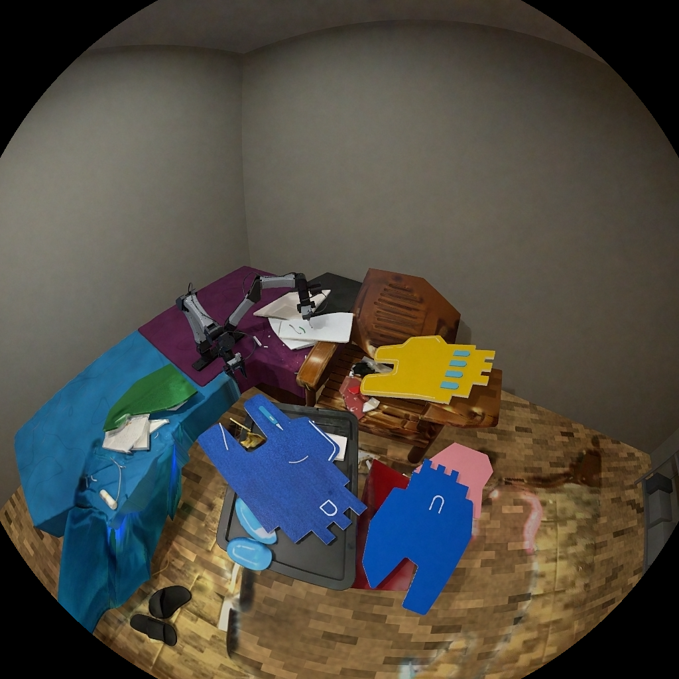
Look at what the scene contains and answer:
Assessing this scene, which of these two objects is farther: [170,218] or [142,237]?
[170,218]

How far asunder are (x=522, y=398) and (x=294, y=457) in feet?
6.393

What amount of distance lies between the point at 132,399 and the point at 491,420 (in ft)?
5.859

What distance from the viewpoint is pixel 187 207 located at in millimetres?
1731

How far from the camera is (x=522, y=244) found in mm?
1301

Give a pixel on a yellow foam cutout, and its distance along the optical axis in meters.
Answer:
(415, 358), 1.416 meters

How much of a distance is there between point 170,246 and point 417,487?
2.319 meters

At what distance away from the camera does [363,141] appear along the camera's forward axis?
1436mm

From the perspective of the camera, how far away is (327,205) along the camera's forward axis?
1861 mm

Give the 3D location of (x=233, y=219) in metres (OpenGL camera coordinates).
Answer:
(-1.013, 1.146, -2.209)

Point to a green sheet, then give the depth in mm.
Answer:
(134, 402), 1019 mm

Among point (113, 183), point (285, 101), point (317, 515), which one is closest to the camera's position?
point (317, 515)

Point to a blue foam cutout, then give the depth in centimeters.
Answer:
(261, 470), 95.8 centimeters

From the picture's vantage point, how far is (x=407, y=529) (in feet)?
2.748

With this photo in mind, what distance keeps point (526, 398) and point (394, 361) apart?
1.384 m

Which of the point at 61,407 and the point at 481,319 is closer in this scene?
the point at 61,407

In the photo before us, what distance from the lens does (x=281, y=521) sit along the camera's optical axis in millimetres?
803

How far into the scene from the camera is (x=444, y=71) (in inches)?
35.29

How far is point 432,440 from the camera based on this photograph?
1270 mm

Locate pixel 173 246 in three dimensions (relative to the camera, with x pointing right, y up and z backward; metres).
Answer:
(-1.353, 0.753, -1.778)
